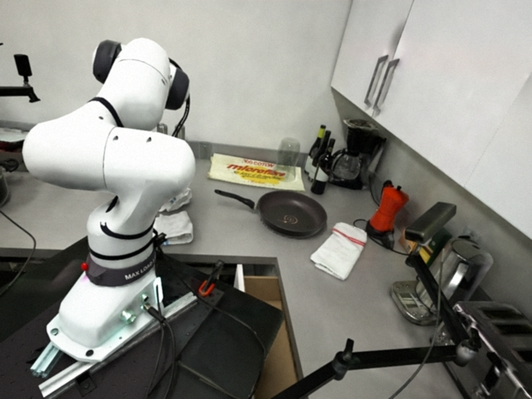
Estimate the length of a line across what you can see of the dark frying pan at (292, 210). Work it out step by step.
True span: about 49.1 cm
Edges: (218, 189), (324, 224)
Span in the image = sqrt((324 - 218)^2 + (224 - 189)^2) = 112 px
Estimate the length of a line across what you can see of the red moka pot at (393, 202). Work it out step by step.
True span: about 21.3 cm
Edges: (375, 229), (399, 185)
Span in the image = sqrt((399 - 375)^2 + (229 - 185)^2) = 50 px
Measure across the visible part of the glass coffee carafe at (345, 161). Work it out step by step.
True span: about 17.7 cm
Edges: (345, 147), (345, 179)
Span in the image = 179 - 147 = 32 px
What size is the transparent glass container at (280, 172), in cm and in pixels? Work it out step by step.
True span: about 23.7 cm
Edges: (282, 181), (290, 137)
Span in the image = sqrt((290 - 282)^2 + (181 - 137)^2) = 45 px
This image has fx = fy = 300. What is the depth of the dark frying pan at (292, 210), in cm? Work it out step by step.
Distance from the camera = focal length * true span / span in the image = 300 * 49.1 / 112 = 131.5 cm
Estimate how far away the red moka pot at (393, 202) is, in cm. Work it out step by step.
Distance from the camera = focal length * true span / span in the image = 300 * 21.3 / 50 = 127.8 cm
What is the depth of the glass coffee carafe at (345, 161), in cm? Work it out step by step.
Distance from the camera = focal length * true span / span in the image = 300 * 17.7 / 32 = 165.9 cm
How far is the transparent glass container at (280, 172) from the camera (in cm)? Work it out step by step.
Distance from the camera = focal length * true span / span in the image = 300 * 23.7 / 45 = 158.0 cm
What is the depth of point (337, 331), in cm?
91.0
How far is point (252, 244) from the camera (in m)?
1.18
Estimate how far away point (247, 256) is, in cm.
112.0
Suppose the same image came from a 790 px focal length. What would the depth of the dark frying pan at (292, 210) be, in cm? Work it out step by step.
Distance from the camera = focal length * true span / span in the image = 790 * 49.1 / 112 = 346.3 cm
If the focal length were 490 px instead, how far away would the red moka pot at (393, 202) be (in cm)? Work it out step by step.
Distance from the camera = focal length * true span / span in the image = 490 * 21.3 / 50 = 208.7 cm
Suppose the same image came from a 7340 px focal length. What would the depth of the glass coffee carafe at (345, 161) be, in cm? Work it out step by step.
Distance from the camera = focal length * true span / span in the image = 7340 * 17.7 / 32 = 4059.9 cm
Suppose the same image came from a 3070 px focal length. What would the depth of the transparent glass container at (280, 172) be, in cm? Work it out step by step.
Distance from the camera = focal length * true span / span in the image = 3070 * 23.7 / 45 = 1616.9 cm
